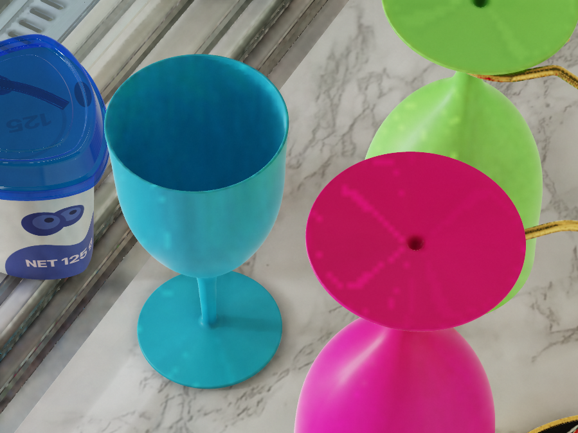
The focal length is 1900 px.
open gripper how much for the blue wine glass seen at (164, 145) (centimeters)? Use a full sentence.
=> The width across the blue wine glass seen at (164, 145) works out to 6.9 cm.
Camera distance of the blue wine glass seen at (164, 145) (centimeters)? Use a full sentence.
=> The depth at the blue wine glass seen at (164, 145) is 92.3 cm.
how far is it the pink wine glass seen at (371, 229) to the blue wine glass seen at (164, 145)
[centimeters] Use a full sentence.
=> The distance separating the pink wine glass seen at (371, 229) and the blue wine glass seen at (164, 145) is roughly 29.3 cm.
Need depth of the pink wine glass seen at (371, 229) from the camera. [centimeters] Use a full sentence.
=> The distance between the lens and the pink wine glass seen at (371, 229) is 65.4 cm.
